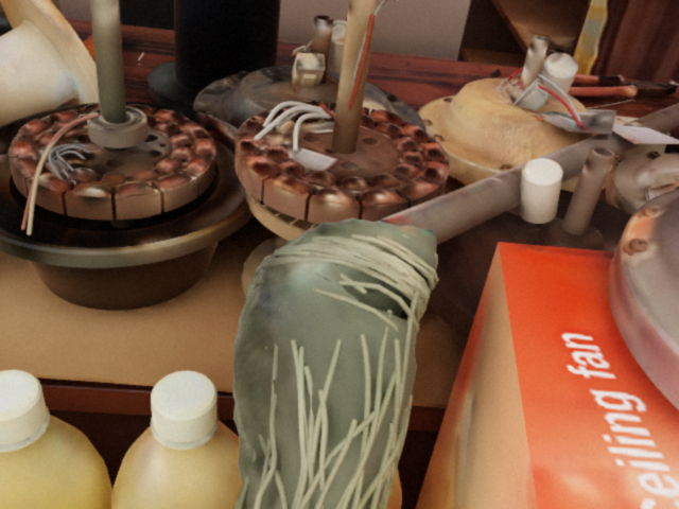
Tell me how far into the scene the surface at (493, 281) sits, measured from the camera. 31.3 cm
What's the camera depth reading for the surface at (303, 87)? 53.7 cm
Depth estimate for the green headed pole at (320, 318), please. 27.2 cm
Which is nearer to the camera, would you say: the surface at (100, 483) or the wound stator at (124, 171)? the surface at (100, 483)
Depth estimate for the surface at (534, 12), please. 187.8 cm
which is deeper the surface at (501, 323) or the surface at (520, 471) the surface at (501, 323)
